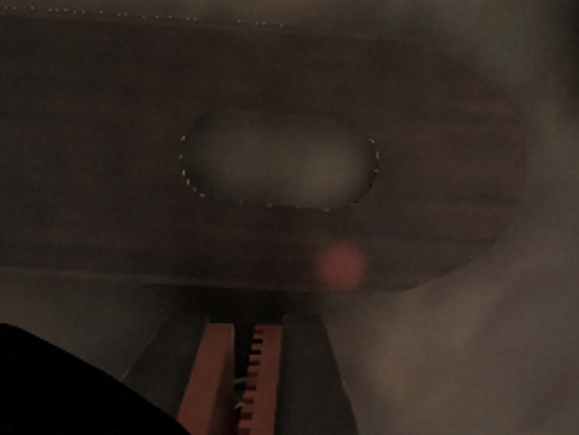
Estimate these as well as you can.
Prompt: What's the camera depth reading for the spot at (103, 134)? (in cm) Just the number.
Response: 14

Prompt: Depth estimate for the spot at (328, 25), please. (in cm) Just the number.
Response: 14

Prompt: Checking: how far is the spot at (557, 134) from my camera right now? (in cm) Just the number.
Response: 14

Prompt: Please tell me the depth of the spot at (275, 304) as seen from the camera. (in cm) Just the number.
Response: 14

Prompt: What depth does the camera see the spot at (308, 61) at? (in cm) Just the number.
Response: 14

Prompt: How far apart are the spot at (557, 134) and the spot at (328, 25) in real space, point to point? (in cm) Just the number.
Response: 3

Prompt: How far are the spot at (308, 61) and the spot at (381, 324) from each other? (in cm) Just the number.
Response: 3

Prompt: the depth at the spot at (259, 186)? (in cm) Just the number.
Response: 14

